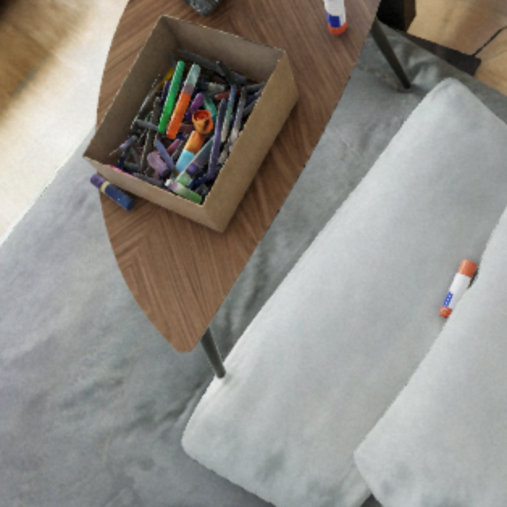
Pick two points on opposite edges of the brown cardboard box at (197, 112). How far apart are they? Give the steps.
Real size ≈ 25.4 cm
Edge pixels: (149, 199), (239, 37)
Apparent size = sqrt((239 - 149)^2 + (199 - 37)^2) = 185 px
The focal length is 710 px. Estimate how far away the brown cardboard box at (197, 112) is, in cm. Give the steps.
Distance from the camera = focal length * real size / apparent size = 710 * 25.4 / 185 = 97.5 cm
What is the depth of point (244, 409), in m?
1.34
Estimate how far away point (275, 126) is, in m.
1.02
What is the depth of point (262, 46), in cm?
95.3
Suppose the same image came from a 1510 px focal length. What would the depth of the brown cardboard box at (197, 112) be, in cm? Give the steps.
Distance from the camera = focal length * real size / apparent size = 1510 * 25.4 / 185 = 207.3 cm
